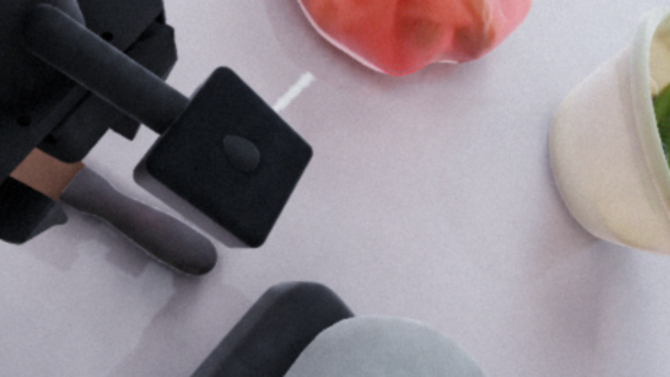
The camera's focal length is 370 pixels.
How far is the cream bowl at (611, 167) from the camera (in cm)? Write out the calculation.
Real span ≈ 29.6 cm
Edges: (652, 9), (652, 253)
Apparent span = 253 − 9 = 244 px
Depth = focal length × real span ÷ apparent span = 370 × 29.6 ÷ 244 = 44.9 cm
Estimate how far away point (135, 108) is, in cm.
10.3
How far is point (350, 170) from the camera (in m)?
0.368
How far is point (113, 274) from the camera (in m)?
0.257
